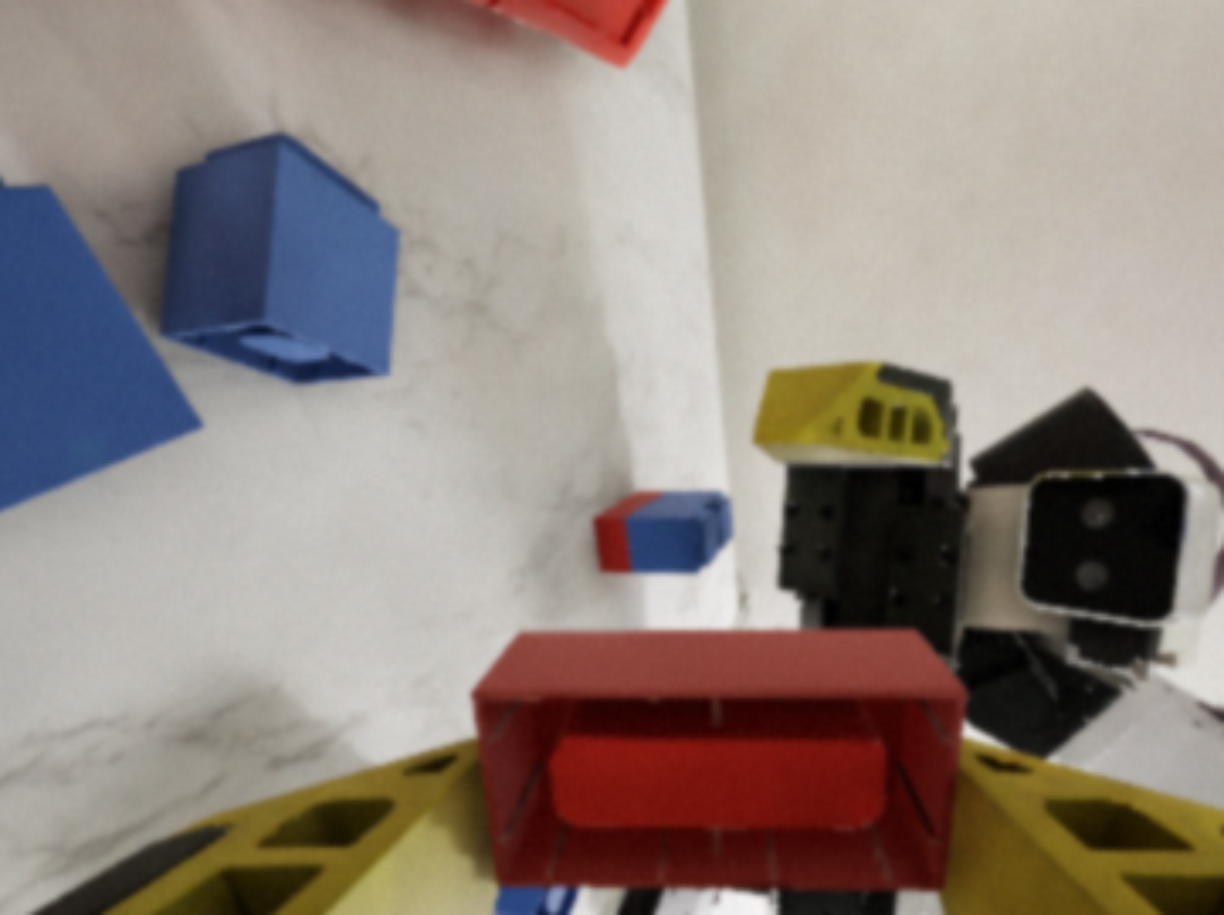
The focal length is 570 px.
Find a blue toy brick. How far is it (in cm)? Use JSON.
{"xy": [22, 367], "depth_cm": 8.2}
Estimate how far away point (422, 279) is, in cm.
19.5
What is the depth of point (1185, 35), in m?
0.425
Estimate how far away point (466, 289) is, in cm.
21.6
